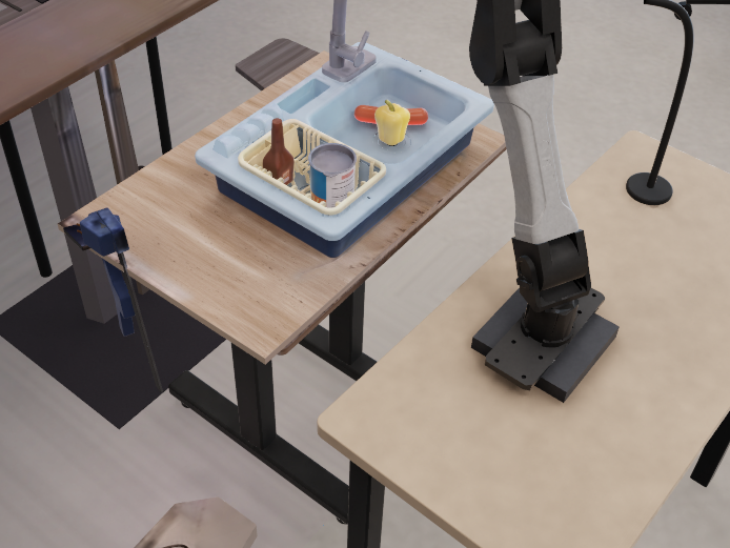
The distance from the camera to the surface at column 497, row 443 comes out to one hundred seventeen centimetres.
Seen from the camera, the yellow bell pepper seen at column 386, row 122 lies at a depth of one hundred forty-four centimetres.
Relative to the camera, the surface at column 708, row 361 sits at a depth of one hundred twenty-seven centimetres.
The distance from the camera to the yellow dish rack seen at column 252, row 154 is one hundred thirty-seven centimetres.
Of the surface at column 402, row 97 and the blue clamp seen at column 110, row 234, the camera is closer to the blue clamp seen at column 110, row 234.
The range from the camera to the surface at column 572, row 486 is one hundred fourteen centimetres.
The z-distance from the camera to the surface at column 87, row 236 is one hundred twenty-eight centimetres.
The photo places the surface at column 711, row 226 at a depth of one hundred forty-six centimetres.
